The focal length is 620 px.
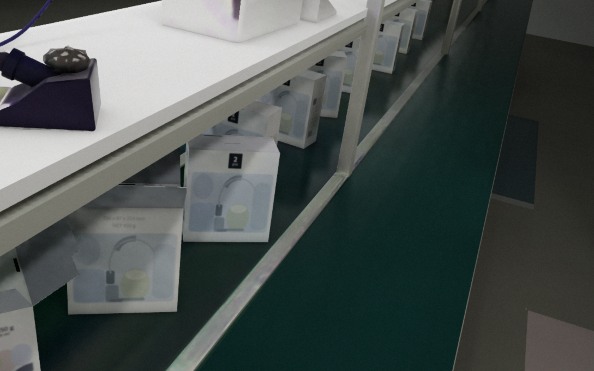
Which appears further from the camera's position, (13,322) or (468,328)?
(468,328)

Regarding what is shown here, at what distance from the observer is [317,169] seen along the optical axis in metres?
1.76

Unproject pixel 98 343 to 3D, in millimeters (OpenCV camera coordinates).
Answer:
(-328, 261, 1008)

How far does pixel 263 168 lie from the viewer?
4.215ft

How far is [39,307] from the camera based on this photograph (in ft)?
3.50

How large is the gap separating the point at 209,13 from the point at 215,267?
50.3 cm

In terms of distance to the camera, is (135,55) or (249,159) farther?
(249,159)

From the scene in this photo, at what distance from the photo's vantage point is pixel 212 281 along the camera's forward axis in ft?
3.97

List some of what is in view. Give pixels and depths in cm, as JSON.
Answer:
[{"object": "black soldering iron stand", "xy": [78, 99], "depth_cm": 61.1}, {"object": "white carton", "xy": [221, 173], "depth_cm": 126.9}]

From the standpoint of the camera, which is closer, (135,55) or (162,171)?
(135,55)

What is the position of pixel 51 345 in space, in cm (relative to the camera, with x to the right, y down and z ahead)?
(-39.9, 26.0, 98.9)

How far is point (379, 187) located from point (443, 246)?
0.995 ft

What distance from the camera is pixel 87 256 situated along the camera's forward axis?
1017 millimetres

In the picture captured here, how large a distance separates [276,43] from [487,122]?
148.4 cm

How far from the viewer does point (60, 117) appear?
61.6 cm

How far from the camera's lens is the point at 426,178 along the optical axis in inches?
70.97

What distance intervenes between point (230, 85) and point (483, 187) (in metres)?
1.12

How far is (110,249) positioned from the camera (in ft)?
3.35
